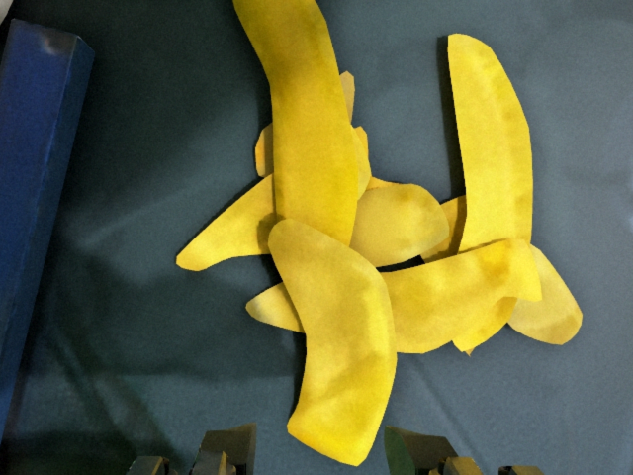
> Does the gap between the lens and the surface at (243, 91) exceed 200 millimeters? Reply YES or NO.
YES.
> What depth does the camera see the yellow curved strip located at (328, 284) at (millimeters)? Number only.
270
> Give me the direct distance from the surface at (206, 390) to the blue sealing machine located at (14, 249). (in millimeters) Number only.
93
> Along the viewing direction, how far away is the surface at (103, 123) (millimeters)? Number only.
284
> What is the distance between the surface at (381, 134) and the surface at (50, 55), measured point to point (millimeters)? Number only.
129
> closer one? the surface at (542, 415) / the surface at (50, 55)
surface at (50, 55)
